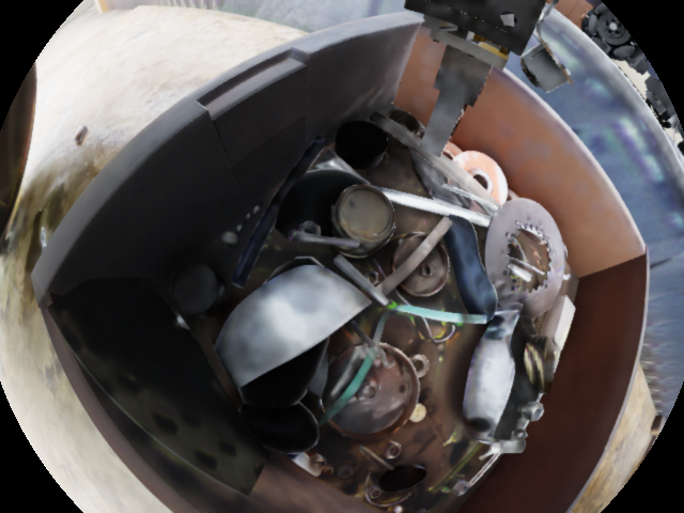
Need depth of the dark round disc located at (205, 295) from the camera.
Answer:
Looks like 12.4 cm.
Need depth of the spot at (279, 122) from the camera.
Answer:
Looks like 12.1 cm.
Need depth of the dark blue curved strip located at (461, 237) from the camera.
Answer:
Looks like 16.1 cm.
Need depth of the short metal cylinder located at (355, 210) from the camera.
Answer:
Looks like 14.2 cm.
